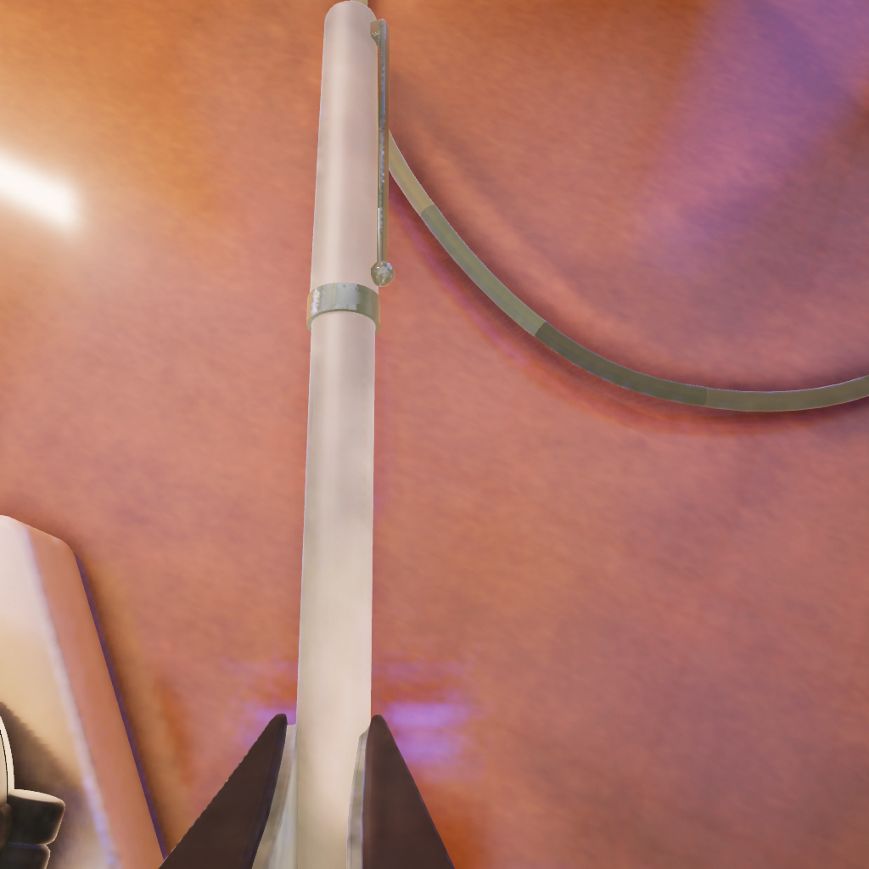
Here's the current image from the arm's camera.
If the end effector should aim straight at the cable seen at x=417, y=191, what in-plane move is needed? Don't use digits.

Right: eleven millimetres, then up: forty-seven millimetres

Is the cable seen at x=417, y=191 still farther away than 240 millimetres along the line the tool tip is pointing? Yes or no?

No

